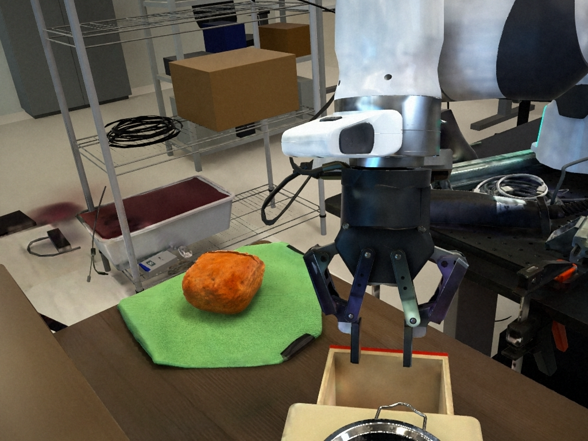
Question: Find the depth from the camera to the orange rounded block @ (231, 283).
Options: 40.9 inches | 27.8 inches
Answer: 27.8 inches

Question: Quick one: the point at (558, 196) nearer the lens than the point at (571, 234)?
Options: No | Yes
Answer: No

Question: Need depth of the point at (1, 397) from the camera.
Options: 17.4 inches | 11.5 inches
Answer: 17.4 inches

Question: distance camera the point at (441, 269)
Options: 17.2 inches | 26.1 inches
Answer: 17.2 inches

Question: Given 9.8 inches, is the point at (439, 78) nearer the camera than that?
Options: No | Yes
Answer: No

